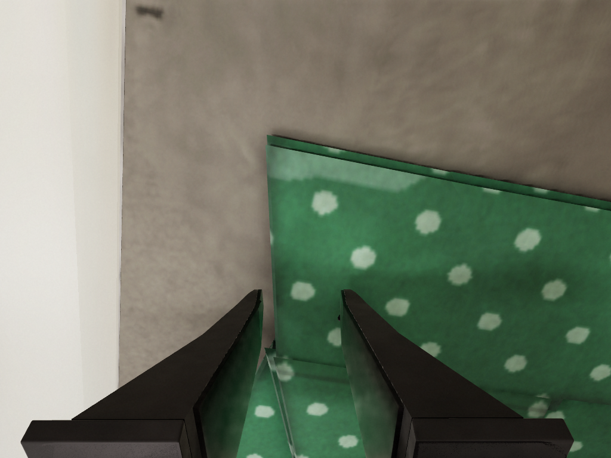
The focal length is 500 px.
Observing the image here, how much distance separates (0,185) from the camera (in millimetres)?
169

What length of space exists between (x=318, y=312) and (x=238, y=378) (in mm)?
59

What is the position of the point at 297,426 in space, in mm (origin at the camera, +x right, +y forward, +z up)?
(-3, 214, -84)

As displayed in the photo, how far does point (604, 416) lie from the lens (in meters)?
0.224

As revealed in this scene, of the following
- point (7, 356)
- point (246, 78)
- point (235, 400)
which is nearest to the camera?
point (235, 400)

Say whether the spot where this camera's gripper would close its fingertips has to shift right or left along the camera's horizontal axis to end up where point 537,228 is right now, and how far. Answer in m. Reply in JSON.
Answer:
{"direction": "right", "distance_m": 0.081}

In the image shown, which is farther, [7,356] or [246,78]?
[7,356]

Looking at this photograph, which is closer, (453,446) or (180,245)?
(453,446)

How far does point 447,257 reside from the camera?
0.176m

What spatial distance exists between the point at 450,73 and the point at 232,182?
3.07 inches

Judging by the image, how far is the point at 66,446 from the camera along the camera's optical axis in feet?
0.300

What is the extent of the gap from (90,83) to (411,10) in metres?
0.097

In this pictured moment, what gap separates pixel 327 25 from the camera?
145mm

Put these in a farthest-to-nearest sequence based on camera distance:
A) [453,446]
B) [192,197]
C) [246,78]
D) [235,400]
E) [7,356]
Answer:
[7,356] > [192,197] > [246,78] > [235,400] > [453,446]

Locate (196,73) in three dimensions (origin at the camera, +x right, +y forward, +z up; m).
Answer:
(-0.033, 0.152, 0.047)

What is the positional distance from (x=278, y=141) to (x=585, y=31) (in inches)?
3.76

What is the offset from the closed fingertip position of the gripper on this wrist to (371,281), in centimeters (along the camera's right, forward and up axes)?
(2.5, 1.0, 0.4)

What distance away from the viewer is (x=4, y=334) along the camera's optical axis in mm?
205

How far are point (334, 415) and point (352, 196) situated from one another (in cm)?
10.0

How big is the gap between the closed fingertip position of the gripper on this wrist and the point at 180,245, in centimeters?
5.0

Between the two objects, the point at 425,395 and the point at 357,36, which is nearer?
the point at 425,395

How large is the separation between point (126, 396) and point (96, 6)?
4.18 inches

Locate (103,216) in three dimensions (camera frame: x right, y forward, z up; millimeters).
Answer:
(-72, 178, 5)

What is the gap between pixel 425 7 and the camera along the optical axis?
14.2 centimetres

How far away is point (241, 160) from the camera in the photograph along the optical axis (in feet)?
0.550

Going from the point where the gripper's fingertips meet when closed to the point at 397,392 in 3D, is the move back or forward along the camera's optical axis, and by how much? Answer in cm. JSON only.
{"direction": "back", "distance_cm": 6.7}

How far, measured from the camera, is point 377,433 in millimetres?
121
